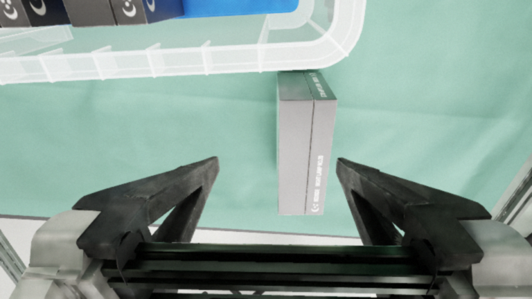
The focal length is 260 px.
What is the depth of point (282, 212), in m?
0.30
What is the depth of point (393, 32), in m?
0.28
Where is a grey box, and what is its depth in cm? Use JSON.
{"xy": [296, 89], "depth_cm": 25.4}
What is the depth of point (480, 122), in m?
0.34
